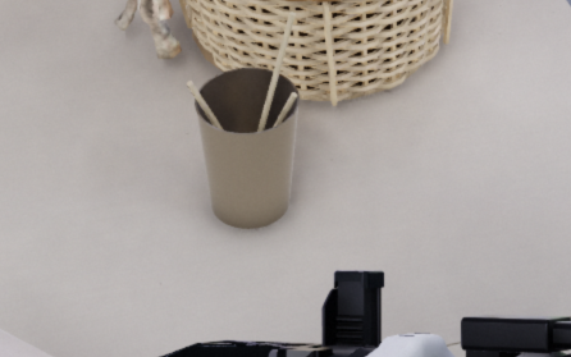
The range from the camera to the thin sticks at (x=281, y=53) is 82.1 centimeters.
Taking depth into account, the thin sticks at (x=281, y=53) and point (x=124, y=296) are 14.7 centimeters apart.
Depth-wise, of point (x=252, y=143) and point (x=540, y=5), the nearer is point (x=252, y=143).
Point (x=533, y=247) and point (x=252, y=143) sit about 15.8 centimeters from each other.
Along the camera's viewing axis, point (x=533, y=247) is 85.4 centimeters out.
distance from point (x=83, y=192) to point (x=503, y=266) is roughly 23.1 centimeters
